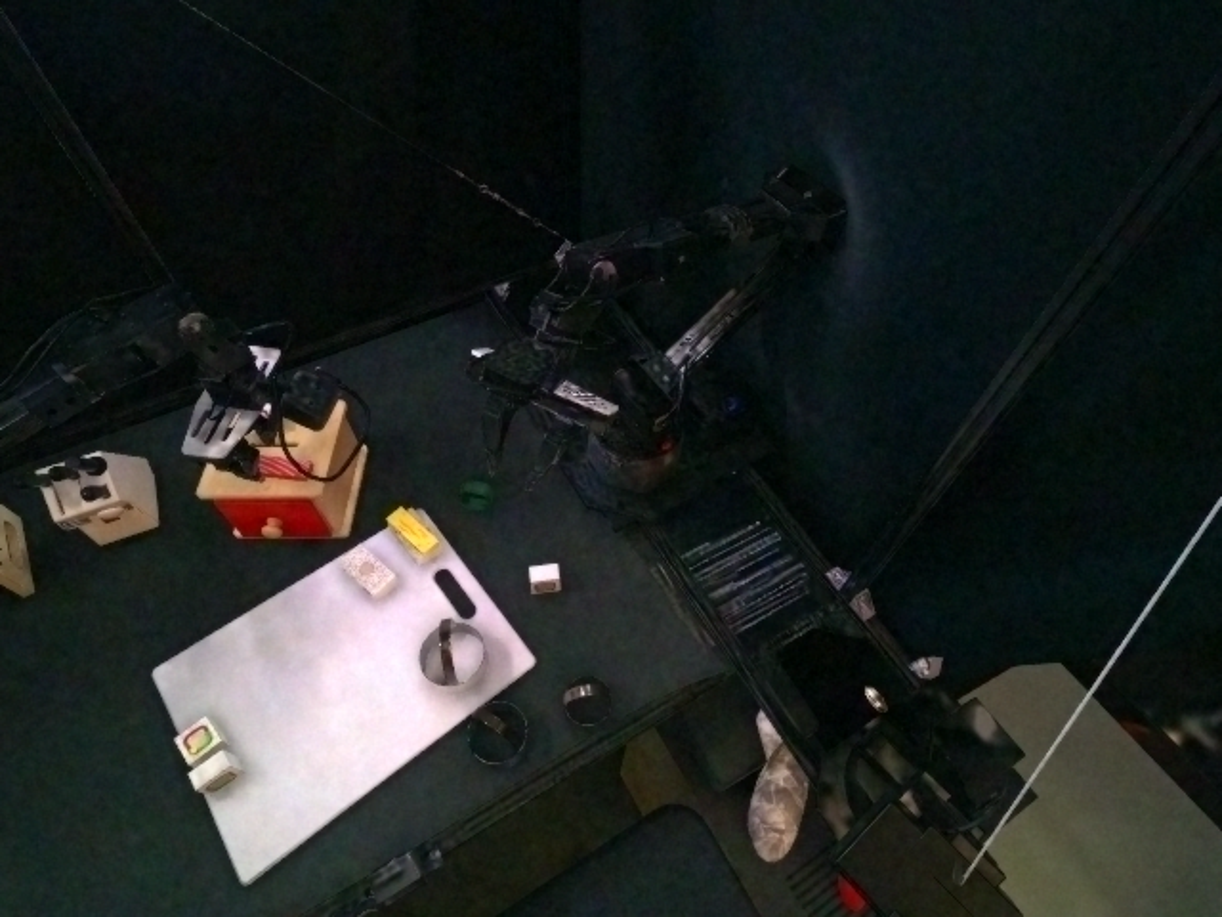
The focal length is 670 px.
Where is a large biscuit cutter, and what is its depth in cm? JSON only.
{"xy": [451, 677], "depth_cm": 73.8}
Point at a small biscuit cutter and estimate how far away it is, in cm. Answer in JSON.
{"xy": [587, 688], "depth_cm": 72.2}
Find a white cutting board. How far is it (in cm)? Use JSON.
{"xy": [304, 671], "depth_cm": 78.9}
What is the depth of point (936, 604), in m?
0.78
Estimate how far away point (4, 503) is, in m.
0.91
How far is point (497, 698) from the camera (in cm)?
78.5
